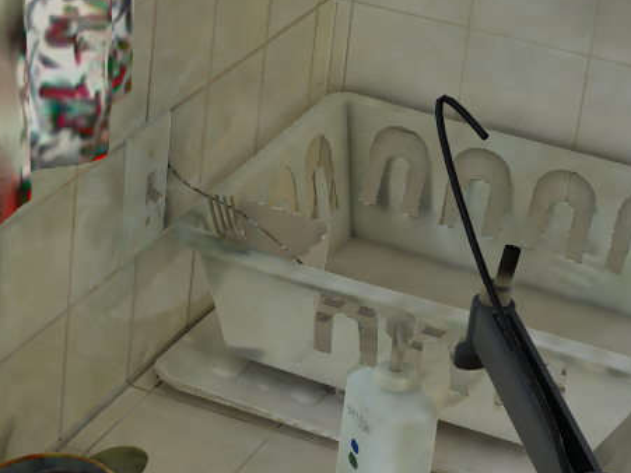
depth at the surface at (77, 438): 1.83 metres
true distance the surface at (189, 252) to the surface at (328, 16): 0.29 metres
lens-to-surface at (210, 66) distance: 1.90 metres
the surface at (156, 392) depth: 1.90 metres
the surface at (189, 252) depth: 1.96 metres
